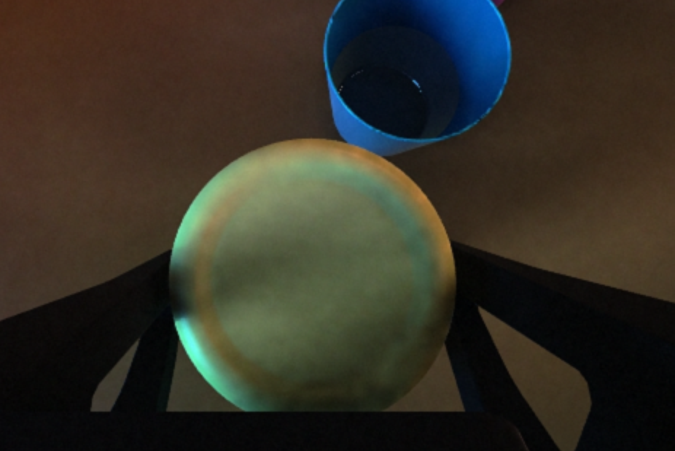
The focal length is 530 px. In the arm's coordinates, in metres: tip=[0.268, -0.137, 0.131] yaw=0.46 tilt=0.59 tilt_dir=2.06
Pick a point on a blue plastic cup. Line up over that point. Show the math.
Blue plastic cup: at (403, 44)
Spot straight below the gripper: (298, 266)
Offset right in the image ≈ 0.056 m
Offset up in the image ≈ 0.112 m
Image right, in the arm's axes = (cos(yaw), sin(yaw)) = (cos(0.46), sin(0.46)) = (0.896, 0.444)
Image up, in the arm's axes = (-sin(yaw), cos(yaw)) = (-0.444, 0.896)
Move = offset right · image right + offset up · image up = 0.056 · (0.896, 0.444) + 0.112 · (-0.444, 0.896) = (0.000, 0.125) m
New position = tip + move = (0.268, -0.137) + (0.000, 0.125) = (0.268, -0.012) m
Length of the move = √(0.000² + 0.125²) = 0.125 m
Lined up before moving (within 0.02 m)? 0.125 ≥ 0.02, so no
